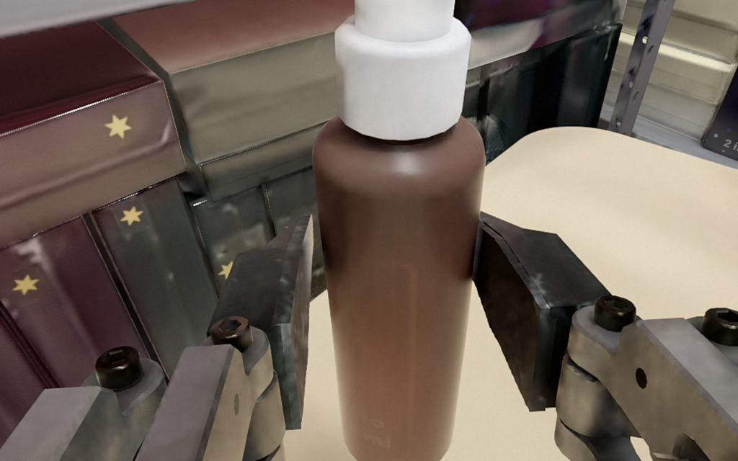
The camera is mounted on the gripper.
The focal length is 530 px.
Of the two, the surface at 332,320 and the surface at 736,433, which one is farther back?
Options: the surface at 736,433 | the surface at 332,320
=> the surface at 332,320
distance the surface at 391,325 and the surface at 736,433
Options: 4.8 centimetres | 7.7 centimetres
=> 7.7 centimetres
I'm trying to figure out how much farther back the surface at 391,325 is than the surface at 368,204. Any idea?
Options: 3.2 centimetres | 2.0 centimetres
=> 2.0 centimetres
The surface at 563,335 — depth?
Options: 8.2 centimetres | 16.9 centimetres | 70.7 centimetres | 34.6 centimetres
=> 8.2 centimetres
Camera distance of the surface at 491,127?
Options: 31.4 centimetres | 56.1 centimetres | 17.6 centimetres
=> 56.1 centimetres
